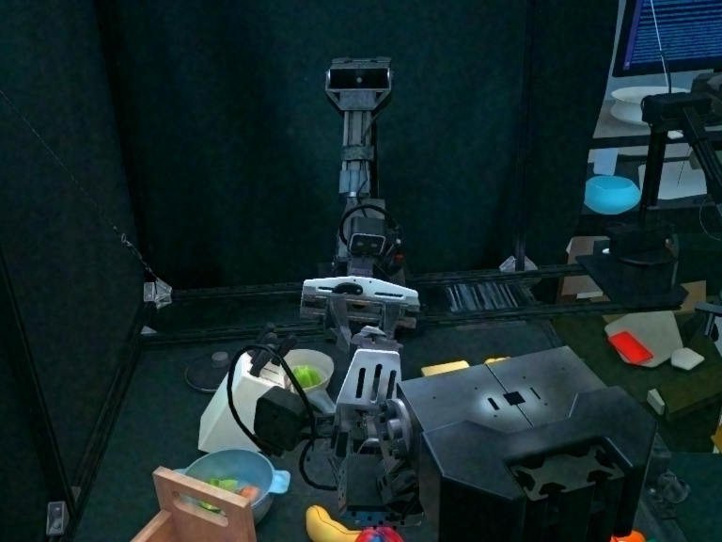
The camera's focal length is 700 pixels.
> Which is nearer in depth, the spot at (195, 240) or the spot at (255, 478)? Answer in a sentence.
I'd say the spot at (255, 478).
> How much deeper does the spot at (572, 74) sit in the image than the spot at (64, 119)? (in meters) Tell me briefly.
by 0.37 m
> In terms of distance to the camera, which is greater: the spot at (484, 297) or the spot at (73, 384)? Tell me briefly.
The spot at (484, 297), I'd say.
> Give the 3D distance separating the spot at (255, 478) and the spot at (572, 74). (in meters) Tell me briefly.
Looks like 0.98 m.
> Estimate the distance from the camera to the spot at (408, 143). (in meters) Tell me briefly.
Somewhere near 1.38 m.
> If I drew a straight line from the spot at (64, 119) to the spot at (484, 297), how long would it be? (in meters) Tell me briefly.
Around 0.82 m, point to point.
